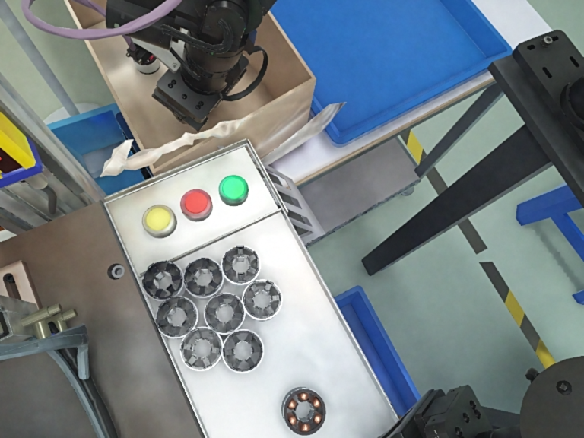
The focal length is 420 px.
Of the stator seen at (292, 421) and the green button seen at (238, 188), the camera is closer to the stator.
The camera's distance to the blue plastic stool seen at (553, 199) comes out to 122.8 cm.
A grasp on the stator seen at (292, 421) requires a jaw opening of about 3.8 cm.
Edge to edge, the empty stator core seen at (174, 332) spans 3.5 cm.
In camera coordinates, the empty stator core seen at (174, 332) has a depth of 35.1 cm.
